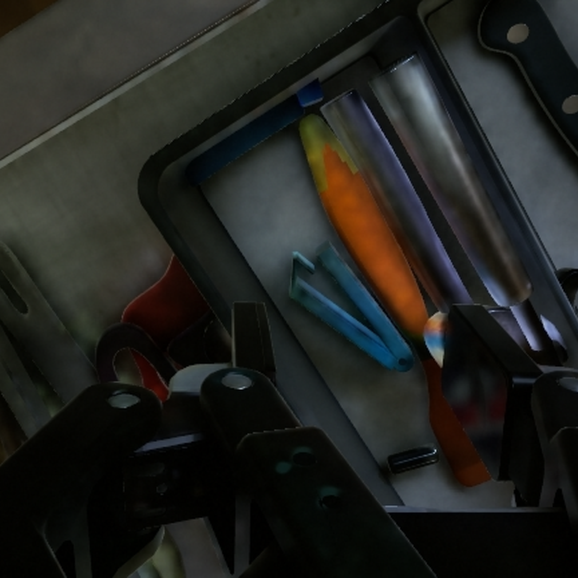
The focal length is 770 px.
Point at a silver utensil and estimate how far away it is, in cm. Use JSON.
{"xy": [494, 260], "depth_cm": 27.6}
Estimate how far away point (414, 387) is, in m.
0.333
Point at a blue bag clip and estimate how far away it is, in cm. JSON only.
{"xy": [387, 351], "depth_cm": 31.3}
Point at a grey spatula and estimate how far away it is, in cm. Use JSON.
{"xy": [70, 368], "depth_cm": 33.9}
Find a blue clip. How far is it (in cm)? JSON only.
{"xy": [196, 173], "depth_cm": 29.2}
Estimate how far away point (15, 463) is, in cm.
10.3
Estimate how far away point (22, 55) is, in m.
0.153
